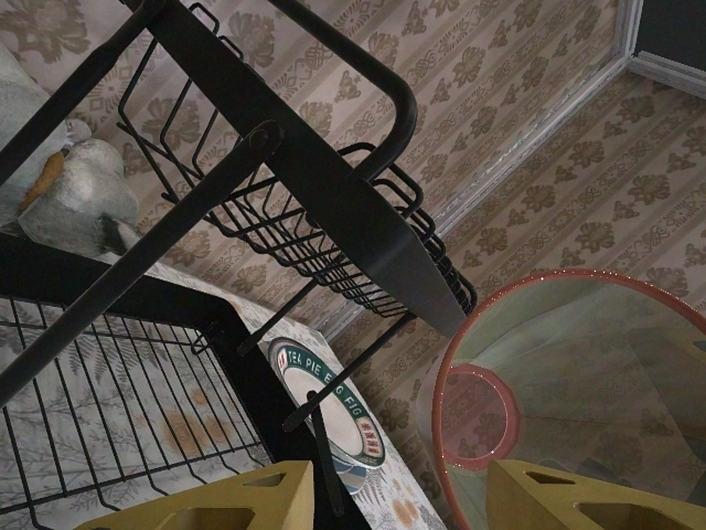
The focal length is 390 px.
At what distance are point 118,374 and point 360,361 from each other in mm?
211

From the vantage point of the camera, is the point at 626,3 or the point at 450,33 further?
the point at 626,3

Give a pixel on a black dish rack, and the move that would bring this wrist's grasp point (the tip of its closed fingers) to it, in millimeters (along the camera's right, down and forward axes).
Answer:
(2,260), offset (-241, -47, 183)

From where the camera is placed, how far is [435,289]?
14.7 centimetres

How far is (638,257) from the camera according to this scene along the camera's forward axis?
2.329ft

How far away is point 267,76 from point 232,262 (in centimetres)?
30.8

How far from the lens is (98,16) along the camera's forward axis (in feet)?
1.239

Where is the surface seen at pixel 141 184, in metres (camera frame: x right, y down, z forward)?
(-0.273, -0.103, 0.502)

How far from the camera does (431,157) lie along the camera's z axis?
77.0 cm

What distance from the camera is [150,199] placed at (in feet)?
1.706

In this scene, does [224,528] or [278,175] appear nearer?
[224,528]

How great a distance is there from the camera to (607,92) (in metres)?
0.852

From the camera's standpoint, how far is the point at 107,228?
37.2 cm

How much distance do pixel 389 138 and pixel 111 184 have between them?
0.376 metres

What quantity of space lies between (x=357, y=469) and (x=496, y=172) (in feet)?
2.202

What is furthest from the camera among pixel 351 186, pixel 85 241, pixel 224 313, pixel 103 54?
pixel 224 313

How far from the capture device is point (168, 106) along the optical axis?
461mm

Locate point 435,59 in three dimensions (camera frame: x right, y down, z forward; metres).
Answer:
(0.133, -0.332, 0.620)
